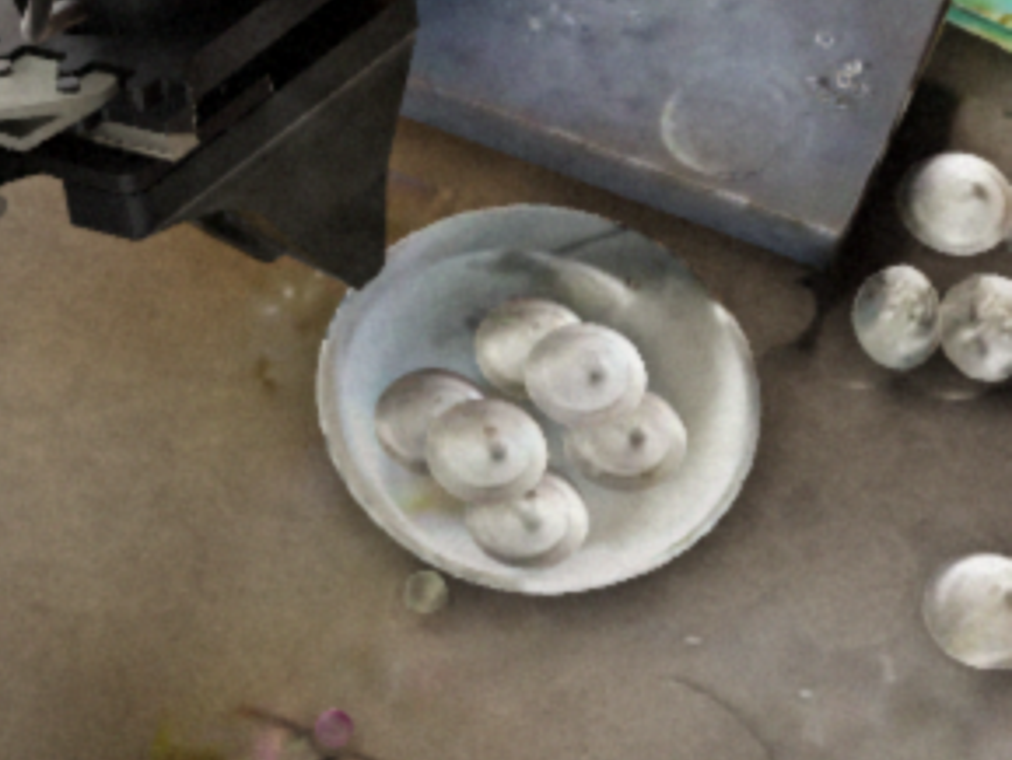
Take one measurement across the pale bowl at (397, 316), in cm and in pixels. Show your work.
Physical size ≈ 10.6 cm
Opposite edges: (318, 399), (759, 399)
Apparent size = 759 − 318 = 441 px
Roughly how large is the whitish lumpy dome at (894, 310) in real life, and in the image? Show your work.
Physical size ≈ 2.4 cm
Opposite edges: (876, 273), (920, 362)
Apparent size = √((920 − 876)² + (362 − 273)²) = 99 px
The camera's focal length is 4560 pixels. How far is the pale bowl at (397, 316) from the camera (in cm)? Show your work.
Distance from the camera = focal length × physical size ÷ apparent size = 4560 × 10.6 ÷ 441 = 109.6 cm
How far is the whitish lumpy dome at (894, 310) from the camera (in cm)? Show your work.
Distance from the camera = focal length × physical size ÷ apparent size = 4560 × 2.4 ÷ 99 = 110.5 cm
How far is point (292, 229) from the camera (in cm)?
105.3
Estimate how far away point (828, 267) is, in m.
1.14
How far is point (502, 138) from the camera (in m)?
1.15
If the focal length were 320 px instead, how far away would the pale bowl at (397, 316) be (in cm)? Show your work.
Distance from the camera = focal length × physical size ÷ apparent size = 320 × 10.6 ÷ 441 = 7.7 cm
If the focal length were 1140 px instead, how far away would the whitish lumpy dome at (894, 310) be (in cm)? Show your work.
Distance from the camera = focal length × physical size ÷ apparent size = 1140 × 2.4 ÷ 99 = 27.6 cm
